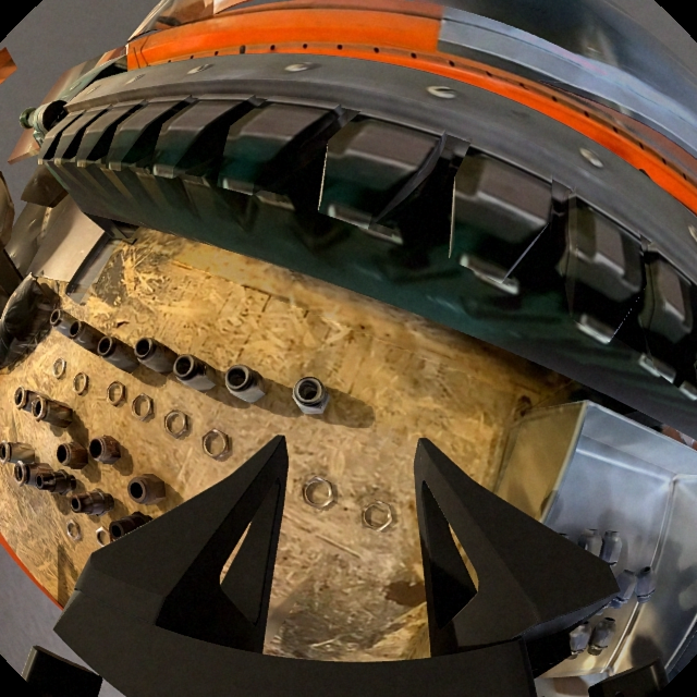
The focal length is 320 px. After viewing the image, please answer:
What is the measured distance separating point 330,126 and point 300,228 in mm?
47

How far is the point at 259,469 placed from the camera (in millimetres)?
76

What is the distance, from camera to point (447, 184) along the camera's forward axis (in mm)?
110

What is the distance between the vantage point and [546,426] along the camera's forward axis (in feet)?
0.665

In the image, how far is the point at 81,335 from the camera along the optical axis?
0.253m

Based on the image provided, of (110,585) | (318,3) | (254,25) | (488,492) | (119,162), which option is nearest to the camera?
(110,585)

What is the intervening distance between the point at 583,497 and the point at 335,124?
14.19 inches

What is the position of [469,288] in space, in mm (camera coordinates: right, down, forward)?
(48, -24, 119)

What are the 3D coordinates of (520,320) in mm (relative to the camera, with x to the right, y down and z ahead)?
(72, -12, 121)

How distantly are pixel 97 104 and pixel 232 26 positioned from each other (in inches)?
11.78

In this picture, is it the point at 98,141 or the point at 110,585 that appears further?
the point at 98,141

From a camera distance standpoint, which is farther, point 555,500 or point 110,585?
point 555,500

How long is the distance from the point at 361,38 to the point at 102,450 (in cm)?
54.5

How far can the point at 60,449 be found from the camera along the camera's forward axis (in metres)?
0.225

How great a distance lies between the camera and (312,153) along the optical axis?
0.112 meters

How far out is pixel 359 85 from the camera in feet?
0.321

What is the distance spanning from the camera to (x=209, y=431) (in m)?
0.260

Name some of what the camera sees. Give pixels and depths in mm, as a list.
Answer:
- long segmented machine [343, 178]: 94 mm
